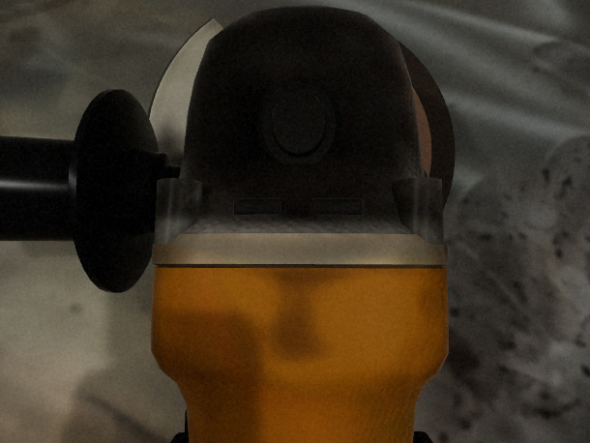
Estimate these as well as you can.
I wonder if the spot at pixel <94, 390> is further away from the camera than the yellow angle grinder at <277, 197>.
Yes
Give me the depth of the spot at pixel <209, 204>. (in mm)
91 millimeters
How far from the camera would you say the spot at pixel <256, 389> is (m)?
0.081 meters
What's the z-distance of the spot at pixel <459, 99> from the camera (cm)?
22.9 centimeters
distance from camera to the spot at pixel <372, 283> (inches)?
3.1 inches
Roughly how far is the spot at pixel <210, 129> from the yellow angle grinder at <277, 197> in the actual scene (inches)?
1.0 inches
